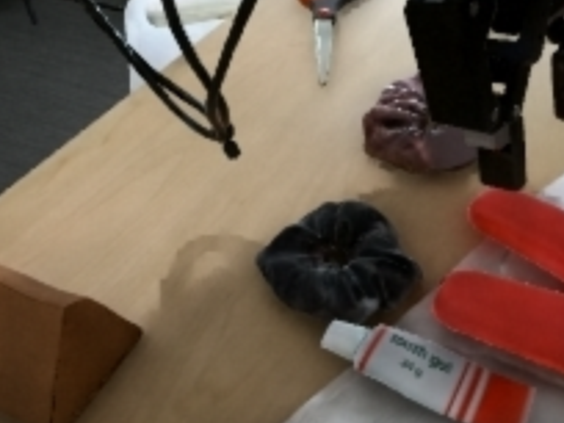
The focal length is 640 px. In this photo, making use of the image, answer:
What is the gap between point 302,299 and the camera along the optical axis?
1.131ft

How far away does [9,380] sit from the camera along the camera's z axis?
303 mm

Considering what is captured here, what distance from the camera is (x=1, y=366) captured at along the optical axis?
306 millimetres

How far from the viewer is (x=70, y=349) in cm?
29.8

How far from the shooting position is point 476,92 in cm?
25.8

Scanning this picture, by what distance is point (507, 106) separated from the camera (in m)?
0.278
